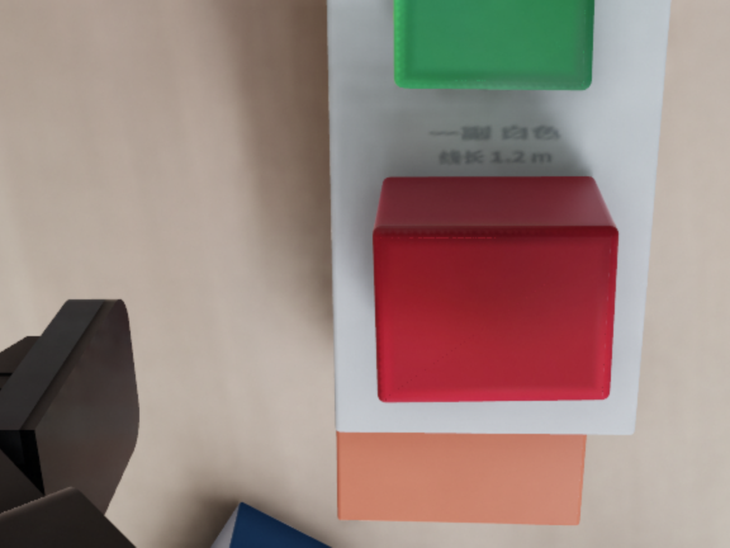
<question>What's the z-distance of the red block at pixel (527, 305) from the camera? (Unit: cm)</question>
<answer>Looks like 17.9 centimeters.</answer>
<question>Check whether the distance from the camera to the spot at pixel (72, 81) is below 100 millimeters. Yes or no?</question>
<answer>No.</answer>
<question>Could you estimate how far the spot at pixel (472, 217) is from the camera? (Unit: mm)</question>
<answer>Approximately 181 millimeters.</answer>
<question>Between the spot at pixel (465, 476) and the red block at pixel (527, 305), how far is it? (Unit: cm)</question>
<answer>About 9.4 centimeters.</answer>
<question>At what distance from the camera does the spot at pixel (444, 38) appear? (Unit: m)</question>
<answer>The spot at pixel (444, 38) sits about 0.158 meters away.</answer>
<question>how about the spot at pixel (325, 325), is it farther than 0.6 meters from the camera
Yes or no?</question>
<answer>No.</answer>
